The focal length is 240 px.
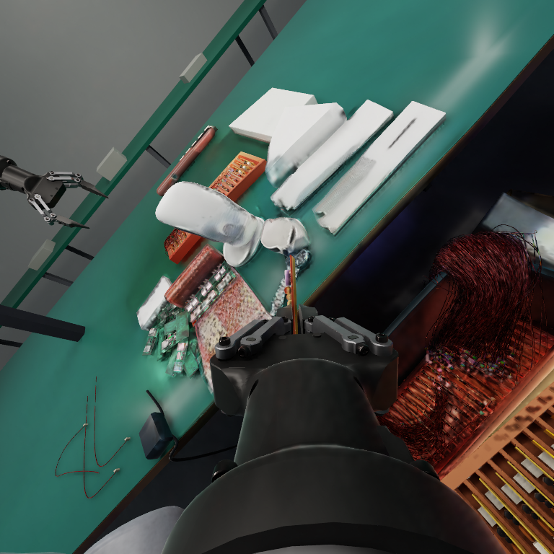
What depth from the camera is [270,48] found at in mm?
1135

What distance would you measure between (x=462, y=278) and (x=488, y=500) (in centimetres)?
30.6

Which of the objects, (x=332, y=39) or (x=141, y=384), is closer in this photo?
(x=141, y=384)

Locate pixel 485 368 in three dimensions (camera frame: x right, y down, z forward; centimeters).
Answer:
(41.3, 18.2, 47.7)

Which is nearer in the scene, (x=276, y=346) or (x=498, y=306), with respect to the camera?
(x=276, y=346)

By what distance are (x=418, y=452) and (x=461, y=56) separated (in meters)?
0.757

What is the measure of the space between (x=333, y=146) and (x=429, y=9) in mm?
409

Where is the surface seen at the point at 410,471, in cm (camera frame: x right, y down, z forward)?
(2.3, 3.3, 4.2)

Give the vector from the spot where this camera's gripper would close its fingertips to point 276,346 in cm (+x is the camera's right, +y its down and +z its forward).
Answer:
(-1.8, 0.9, -10.5)

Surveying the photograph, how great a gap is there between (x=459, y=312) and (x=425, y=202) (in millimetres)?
942

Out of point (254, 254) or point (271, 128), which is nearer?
point (254, 254)

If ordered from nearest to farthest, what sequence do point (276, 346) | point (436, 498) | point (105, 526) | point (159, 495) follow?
point (436, 498), point (276, 346), point (105, 526), point (159, 495)

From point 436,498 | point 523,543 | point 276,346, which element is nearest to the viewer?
point 436,498

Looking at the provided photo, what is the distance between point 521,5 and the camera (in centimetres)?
40.6

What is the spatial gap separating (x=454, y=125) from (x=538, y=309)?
36.2 centimetres

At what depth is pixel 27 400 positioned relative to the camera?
0.899 meters

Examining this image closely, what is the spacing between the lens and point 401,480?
1.53 inches

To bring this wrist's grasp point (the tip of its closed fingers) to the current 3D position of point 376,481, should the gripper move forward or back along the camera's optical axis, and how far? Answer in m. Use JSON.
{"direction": "back", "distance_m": 0.198}

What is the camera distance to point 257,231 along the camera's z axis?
51.5 centimetres

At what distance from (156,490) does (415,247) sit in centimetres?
187.5

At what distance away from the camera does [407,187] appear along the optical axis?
374 millimetres

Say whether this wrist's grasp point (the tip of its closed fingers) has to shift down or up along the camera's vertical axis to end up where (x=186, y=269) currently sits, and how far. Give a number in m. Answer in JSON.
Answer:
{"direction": "up", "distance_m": 0.046}

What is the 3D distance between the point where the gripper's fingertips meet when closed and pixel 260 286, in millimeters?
233

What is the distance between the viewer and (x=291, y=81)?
0.818 m

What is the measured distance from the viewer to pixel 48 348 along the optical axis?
1031mm

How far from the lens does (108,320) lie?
2.625 ft

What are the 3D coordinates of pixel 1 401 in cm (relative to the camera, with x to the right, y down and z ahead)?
(-123.4, 55.6, 107.8)
